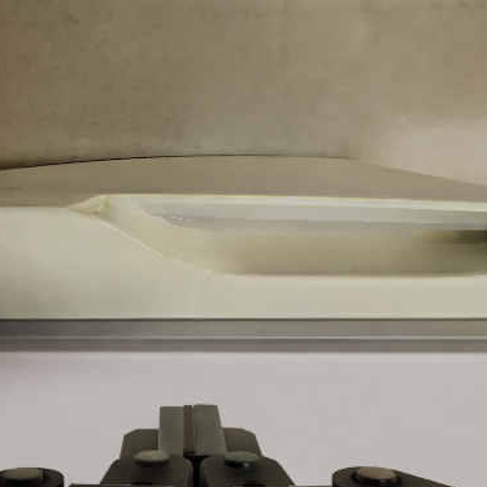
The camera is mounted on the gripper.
Q1. Robot, how far forward along the gripper's axis is the point at [429, 201] from your fingertips (inches)? Roughly is fine.
A1. 4 inches

Q2. Robot, how far forward along the gripper's axis is the door at [268, 269] from your fingertips (inches)? Roughly is fine.
A2. 4 inches

Q3. Robot, how far forward along the gripper's axis is the point at [375, 460] from your fingertips (inches)? Roughly is fine.
A3. 4 inches

Q4. How far should you strafe to line up with the door at [268, 269] (inches)? Roughly is fine.
A4. right 1 inch

Q5. In the picture from the camera on the wrist, what's the up/down difference between the point at [429, 201] and the gripper's direction line (inches)? Roughly is fine.
A5. up 2 inches

Q6. Horizontal alignment with the point at [375, 460] requires moving which way, left or right?
A6. right

